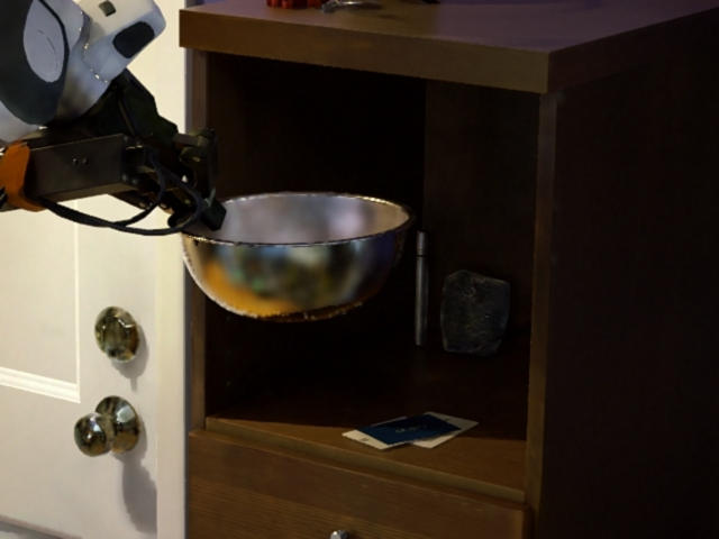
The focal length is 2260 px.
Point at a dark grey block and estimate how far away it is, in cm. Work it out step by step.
Pixel: (467, 329)
Edges: (468, 353), (479, 274)
Apparent size = sqrt((479 - 468)**2 + (353 - 274)**2) = 80 px
Actual size ~ 8.2 cm
Depth = focal length * actual size / apparent size = 2260 * 8.2 / 80 = 231.7 cm
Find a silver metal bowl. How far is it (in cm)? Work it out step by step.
Pixel: (256, 237)
Edges: (183, 256), (401, 256)
Apparent size = 401 - 183 = 218 px
Actual size ~ 16.8 cm
Depth = focal length * actual size / apparent size = 2260 * 16.8 / 218 = 174.2 cm
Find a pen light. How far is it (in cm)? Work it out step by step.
Pixel: (424, 279)
Edges: (420, 344), (423, 229)
Apparent size = sqrt((423 - 420)**2 + (344 - 229)**2) = 115 px
Actual size ~ 12.2 cm
Depth = focal length * actual size / apparent size = 2260 * 12.2 / 115 = 239.8 cm
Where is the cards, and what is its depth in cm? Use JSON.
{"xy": [384, 435], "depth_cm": 203.2}
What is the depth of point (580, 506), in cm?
197.0
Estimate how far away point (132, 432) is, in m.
2.663
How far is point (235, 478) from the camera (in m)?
2.057
